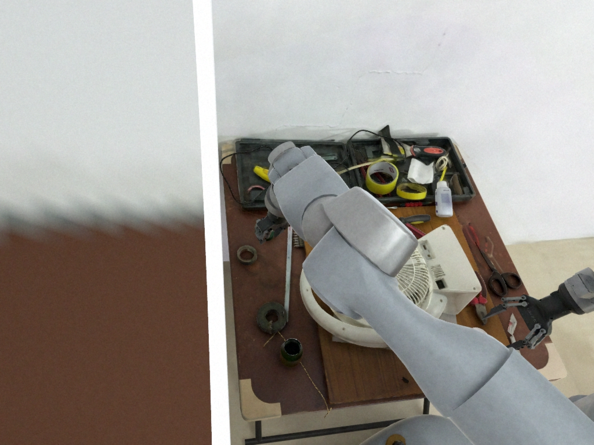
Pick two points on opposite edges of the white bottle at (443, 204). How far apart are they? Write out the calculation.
Actual size: about 8.5 cm
Opposite edges: (443, 187), (444, 217)
Size in pixels = sqrt((444 - 443)^2 + (217 - 187)^2) = 30 px
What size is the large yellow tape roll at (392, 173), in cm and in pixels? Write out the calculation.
Actual size: about 9.7 cm
Opposite edges: (378, 193), (384, 161)
Size in pixels = sqrt((384 - 378)^2 + (193 - 161)^2) = 33 px
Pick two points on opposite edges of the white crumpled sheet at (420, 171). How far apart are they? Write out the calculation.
Actual size: about 7.4 cm
Opposite edges: (409, 170), (433, 174)
Size in pixels = sqrt((433 - 409)^2 + (174 - 170)^2) = 24 px
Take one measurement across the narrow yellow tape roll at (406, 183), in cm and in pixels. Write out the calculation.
Actual size: about 8.3 cm
Opposite edges: (396, 189), (426, 192)
Size in pixels = sqrt((426 - 396)^2 + (192 - 189)^2) = 30 px
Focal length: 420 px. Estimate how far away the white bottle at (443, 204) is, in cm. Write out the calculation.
Depth = focal length * actual size / size in pixels = 420 * 8.5 / 30 = 119.0 cm
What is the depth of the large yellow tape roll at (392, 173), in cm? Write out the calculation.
Depth = focal length * actual size / size in pixels = 420 * 9.7 / 33 = 123.5 cm
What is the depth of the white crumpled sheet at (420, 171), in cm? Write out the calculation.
Depth = focal length * actual size / size in pixels = 420 * 7.4 / 24 = 129.5 cm
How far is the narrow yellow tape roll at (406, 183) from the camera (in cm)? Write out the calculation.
Depth = focal length * actual size / size in pixels = 420 * 8.3 / 30 = 116.2 cm
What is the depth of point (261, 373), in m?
0.901
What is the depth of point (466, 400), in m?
0.355
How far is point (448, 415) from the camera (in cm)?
37.6
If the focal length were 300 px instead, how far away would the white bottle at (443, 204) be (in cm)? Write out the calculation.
Depth = focal length * actual size / size in pixels = 300 * 8.5 / 30 = 85.0 cm
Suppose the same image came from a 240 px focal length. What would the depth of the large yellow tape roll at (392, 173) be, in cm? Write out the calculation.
Depth = focal length * actual size / size in pixels = 240 * 9.7 / 33 = 70.5 cm
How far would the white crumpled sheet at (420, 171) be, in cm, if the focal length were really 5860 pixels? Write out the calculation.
Depth = focal length * actual size / size in pixels = 5860 * 7.4 / 24 = 1806.8 cm
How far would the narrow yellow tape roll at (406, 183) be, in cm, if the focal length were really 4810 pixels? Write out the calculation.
Depth = focal length * actual size / size in pixels = 4810 * 8.3 / 30 = 1330.8 cm
